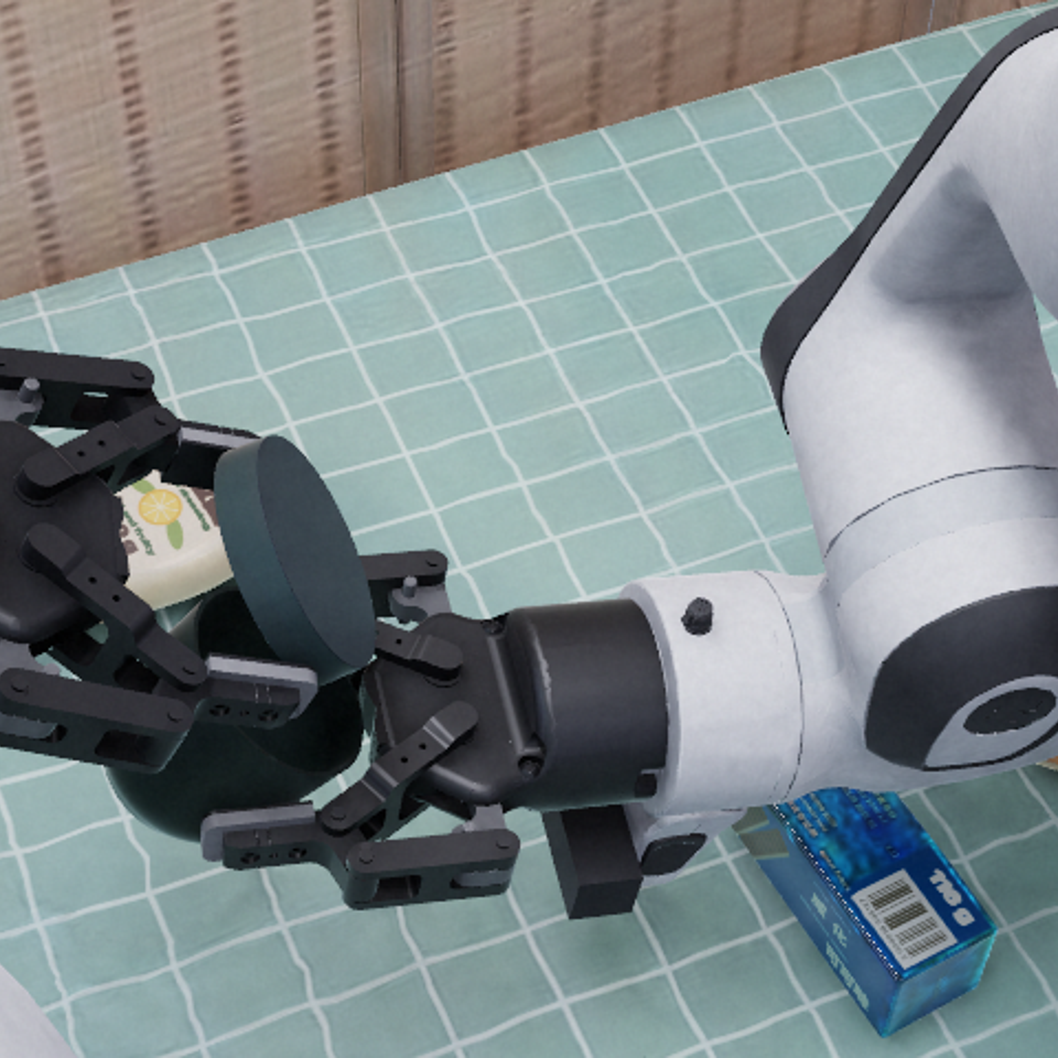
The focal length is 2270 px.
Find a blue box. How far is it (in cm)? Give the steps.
Location: (849, 856)
Opposite edges: (808, 934), (934, 844)
Size in the image = √((934 − 808)² + (934 − 844)²) = 155 px
Physical size ≈ 6.7 cm
Depth = focal length × physical size / size in the image = 2270 × 6.7 / 155 = 98.1 cm
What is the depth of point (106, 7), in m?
1.281
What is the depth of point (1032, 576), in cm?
73.9
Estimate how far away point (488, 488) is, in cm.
111.6
